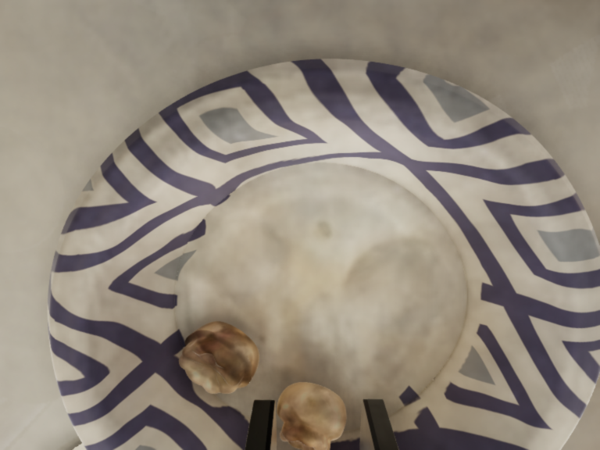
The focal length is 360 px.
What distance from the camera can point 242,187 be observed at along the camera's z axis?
11.6cm

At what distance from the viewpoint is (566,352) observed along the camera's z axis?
0.320 ft

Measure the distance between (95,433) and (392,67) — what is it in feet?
0.40

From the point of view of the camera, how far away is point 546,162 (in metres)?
0.08

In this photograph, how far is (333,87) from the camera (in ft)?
0.26

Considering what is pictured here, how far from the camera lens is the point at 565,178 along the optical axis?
87mm

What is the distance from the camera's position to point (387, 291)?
0.420ft

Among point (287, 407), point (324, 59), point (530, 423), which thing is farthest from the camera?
point (287, 407)

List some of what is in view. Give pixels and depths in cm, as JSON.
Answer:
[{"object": "dumpling", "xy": [316, 403], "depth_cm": 12.2}]

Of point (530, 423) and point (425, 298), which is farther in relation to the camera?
point (425, 298)

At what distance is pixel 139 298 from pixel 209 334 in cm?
2.7

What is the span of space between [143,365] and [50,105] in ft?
0.29

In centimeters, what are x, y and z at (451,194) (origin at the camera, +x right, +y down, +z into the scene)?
(4.4, -0.9, 10.4)

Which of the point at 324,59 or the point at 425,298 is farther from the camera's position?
the point at 425,298

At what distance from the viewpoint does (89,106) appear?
11.6 centimetres

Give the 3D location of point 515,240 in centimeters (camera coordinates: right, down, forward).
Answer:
(5.9, 0.4, 9.8)

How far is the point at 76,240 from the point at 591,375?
0.14m

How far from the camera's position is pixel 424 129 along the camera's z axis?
8.3 centimetres
